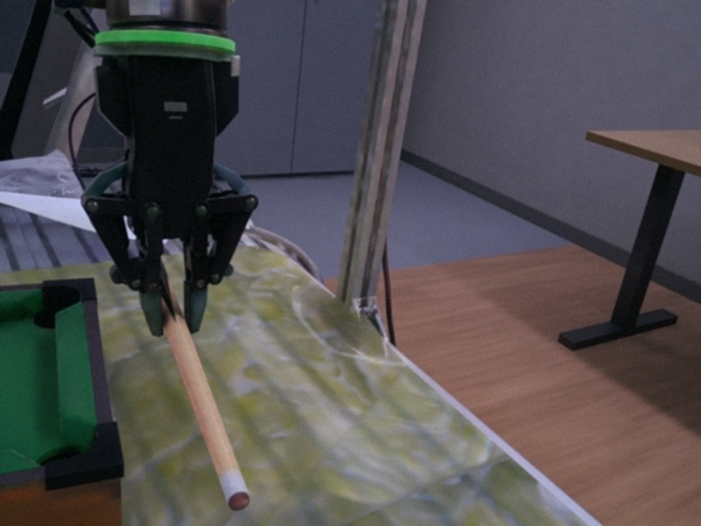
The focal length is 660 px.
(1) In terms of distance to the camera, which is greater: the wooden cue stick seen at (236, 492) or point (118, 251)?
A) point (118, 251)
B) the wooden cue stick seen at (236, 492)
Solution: A
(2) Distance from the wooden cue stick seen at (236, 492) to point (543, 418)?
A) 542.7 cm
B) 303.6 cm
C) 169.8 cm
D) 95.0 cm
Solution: C
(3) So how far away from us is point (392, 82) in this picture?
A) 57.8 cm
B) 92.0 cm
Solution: A
